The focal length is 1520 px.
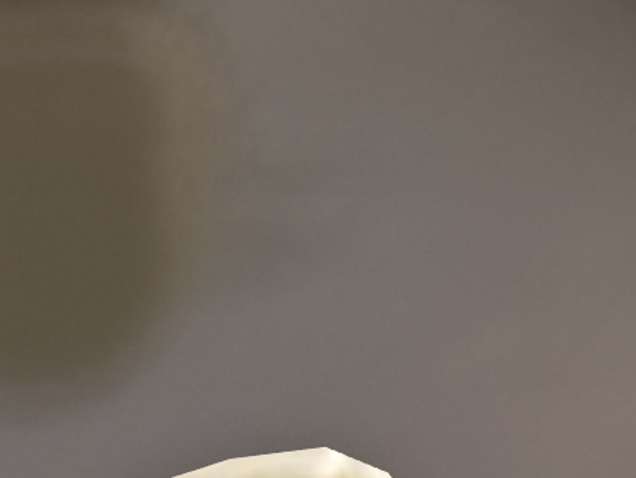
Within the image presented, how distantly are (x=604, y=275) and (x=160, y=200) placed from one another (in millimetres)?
50

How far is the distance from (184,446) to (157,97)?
39 mm

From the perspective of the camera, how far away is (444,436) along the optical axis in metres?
0.167

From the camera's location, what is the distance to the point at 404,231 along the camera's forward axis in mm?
153

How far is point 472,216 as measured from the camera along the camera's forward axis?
0.154 metres

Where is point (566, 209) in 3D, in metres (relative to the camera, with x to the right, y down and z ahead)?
(0.026, -0.003, 0.157)

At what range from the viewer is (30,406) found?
15.0cm

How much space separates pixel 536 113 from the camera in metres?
0.151

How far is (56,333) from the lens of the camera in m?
0.147

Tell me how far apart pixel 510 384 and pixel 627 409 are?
0.63 inches

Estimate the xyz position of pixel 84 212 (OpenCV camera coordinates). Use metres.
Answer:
(-0.022, -0.002, 0.142)

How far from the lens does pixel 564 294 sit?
16.2 cm

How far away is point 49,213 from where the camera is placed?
14.1 cm

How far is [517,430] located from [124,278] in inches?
1.97

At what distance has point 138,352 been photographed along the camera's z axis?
150mm

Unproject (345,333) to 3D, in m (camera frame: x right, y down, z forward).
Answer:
(0.003, 0.010, 0.156)

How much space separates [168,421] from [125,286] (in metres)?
0.017
